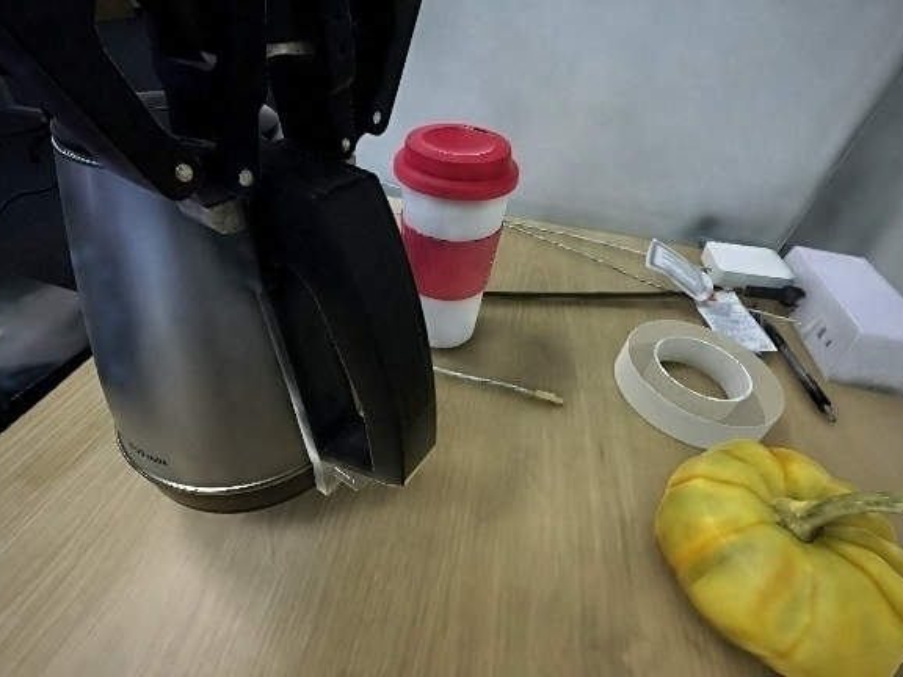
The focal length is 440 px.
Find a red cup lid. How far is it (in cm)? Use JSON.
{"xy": [453, 165], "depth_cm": 29.6}
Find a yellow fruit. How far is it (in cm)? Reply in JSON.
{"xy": [831, 553], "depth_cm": 22.8}
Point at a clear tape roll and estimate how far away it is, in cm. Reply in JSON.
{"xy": [704, 351], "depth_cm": 41.5}
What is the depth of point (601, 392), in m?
0.393
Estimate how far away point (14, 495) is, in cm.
27.9
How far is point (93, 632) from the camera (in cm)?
23.0
